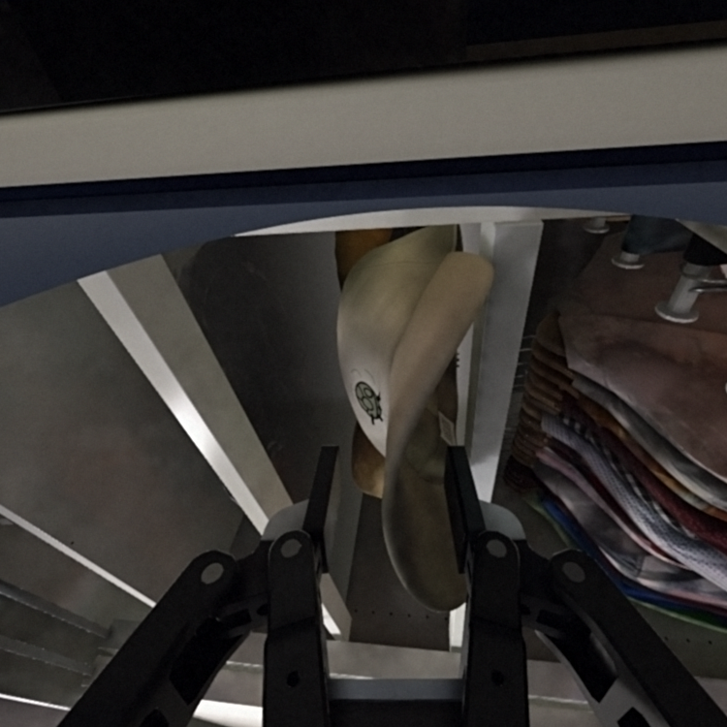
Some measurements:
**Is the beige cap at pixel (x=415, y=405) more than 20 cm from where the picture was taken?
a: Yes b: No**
b: No

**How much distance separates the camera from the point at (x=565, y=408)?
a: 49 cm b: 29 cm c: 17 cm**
a: 49 cm

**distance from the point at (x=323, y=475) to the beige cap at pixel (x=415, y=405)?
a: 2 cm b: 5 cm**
b: 5 cm

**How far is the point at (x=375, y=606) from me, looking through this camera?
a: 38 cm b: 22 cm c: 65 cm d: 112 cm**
c: 65 cm

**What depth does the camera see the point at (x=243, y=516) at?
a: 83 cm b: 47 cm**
a: 83 cm

